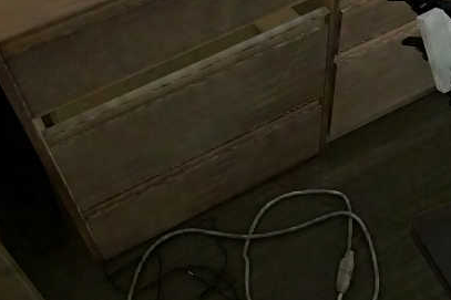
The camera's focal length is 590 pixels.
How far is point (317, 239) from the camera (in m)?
1.38
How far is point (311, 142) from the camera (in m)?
1.49
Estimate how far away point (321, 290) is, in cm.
130.2
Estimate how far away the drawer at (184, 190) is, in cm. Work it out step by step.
Physical span: about 60.4 cm
Edge pixels: (93, 236), (321, 122)
Span in the image = sqrt((321 - 93)^2 + (236 - 122)^2) = 255 px
Depth = focal length * physical span / span in the image = 590 * 60.4 / 255 = 139.7 cm
